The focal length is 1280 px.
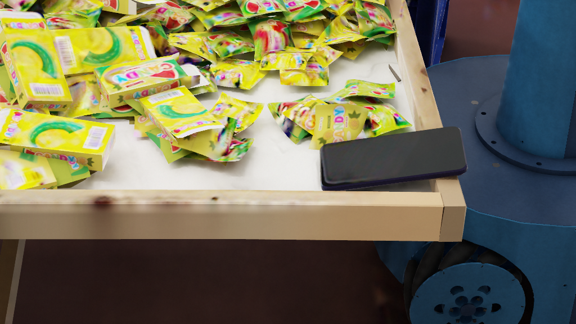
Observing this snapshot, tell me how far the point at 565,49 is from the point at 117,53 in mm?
794

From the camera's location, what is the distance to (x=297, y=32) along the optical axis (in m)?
1.58

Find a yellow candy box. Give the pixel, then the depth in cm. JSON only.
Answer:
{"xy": [187, 120], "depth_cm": 135.4}

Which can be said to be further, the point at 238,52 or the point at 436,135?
the point at 238,52

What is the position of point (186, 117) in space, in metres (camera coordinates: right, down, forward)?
(-0.108, -0.047, 1.360)

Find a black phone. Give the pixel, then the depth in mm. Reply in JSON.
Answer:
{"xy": [405, 154], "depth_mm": 1337}

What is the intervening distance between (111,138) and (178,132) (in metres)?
0.07

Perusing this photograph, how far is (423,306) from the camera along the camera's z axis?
2007 mm

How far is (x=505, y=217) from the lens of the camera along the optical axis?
76.42 inches

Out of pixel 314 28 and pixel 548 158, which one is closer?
pixel 314 28

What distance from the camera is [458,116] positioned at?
216.9 centimetres

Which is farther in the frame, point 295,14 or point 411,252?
point 411,252

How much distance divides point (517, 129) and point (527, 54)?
134 mm

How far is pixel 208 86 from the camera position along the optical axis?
1457mm

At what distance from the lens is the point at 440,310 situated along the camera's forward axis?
2117 millimetres

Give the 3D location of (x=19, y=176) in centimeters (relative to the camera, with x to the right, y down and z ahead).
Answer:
(-27.1, 1.4, 129.0)

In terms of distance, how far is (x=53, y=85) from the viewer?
1.40 metres

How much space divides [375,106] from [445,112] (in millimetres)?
771

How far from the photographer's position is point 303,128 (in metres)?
1.39
